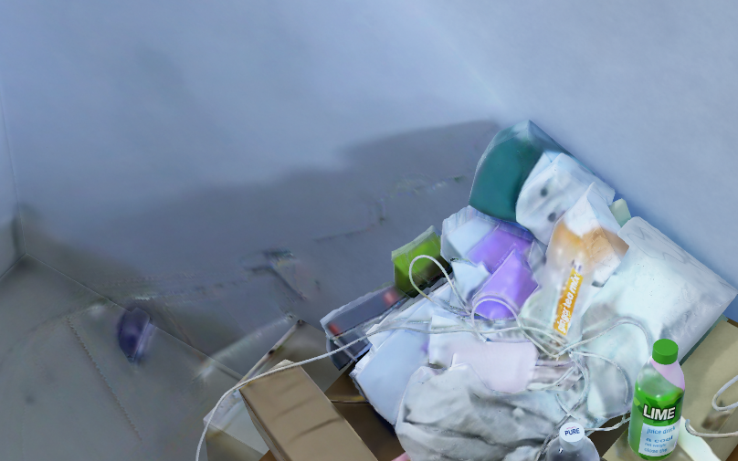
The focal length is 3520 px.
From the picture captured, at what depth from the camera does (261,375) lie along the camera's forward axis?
4.530 metres

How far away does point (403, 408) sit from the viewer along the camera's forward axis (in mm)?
4422

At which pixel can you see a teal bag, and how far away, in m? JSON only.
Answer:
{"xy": [522, 140], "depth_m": 4.653}

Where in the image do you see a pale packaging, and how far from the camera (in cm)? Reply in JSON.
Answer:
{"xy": [507, 375], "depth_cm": 440.6}

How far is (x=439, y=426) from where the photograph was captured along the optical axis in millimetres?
4371

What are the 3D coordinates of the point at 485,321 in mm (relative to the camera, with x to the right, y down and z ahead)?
(149, 117, 4501)

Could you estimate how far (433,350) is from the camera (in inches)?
176.31

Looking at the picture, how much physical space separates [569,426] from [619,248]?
1.047 ft

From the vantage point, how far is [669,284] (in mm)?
4530

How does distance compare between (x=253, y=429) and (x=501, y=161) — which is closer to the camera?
(x=501, y=161)

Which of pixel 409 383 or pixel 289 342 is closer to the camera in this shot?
pixel 409 383

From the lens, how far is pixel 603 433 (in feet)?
15.009

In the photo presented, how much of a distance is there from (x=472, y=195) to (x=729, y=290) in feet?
1.181

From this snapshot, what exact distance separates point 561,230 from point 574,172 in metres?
0.109

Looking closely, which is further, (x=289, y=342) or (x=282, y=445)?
(x=289, y=342)

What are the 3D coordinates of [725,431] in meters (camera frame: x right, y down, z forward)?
(0.455, 0.256, 4.482)

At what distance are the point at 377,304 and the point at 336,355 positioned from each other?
0.086 meters

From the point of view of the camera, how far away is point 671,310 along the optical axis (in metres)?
4.521

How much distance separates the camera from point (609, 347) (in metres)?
4.461
